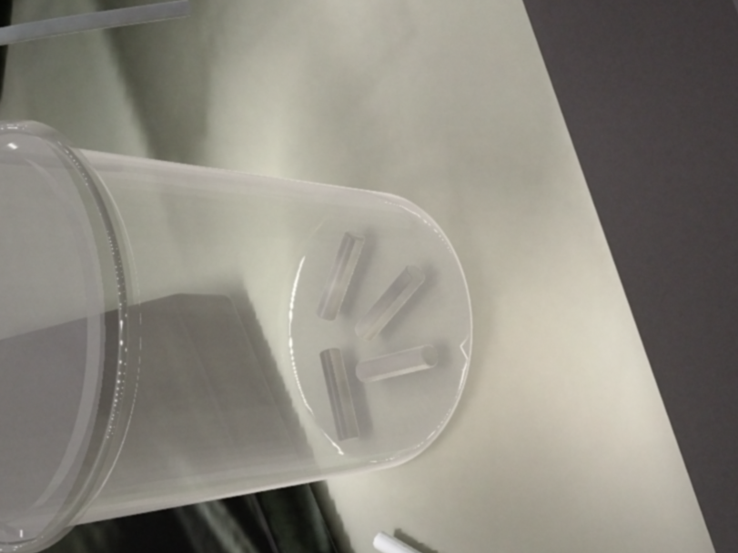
pixel x=211, y=98/pixel x=458, y=424 closer to camera - Pixel x=458, y=424.
closest to lens, pixel x=675, y=447 or pixel x=690, y=218 - Pixel x=690, y=218.
camera range gap pixel x=197, y=90 over pixel x=516, y=363 - 109 millimetres.
viewer distance to pixel x=119, y=112 - 563 millimetres.
pixel x=119, y=112 → pixel x=458, y=424 length - 210 millimetres.
pixel x=690, y=218–pixel x=516, y=363 distance - 105 millimetres.
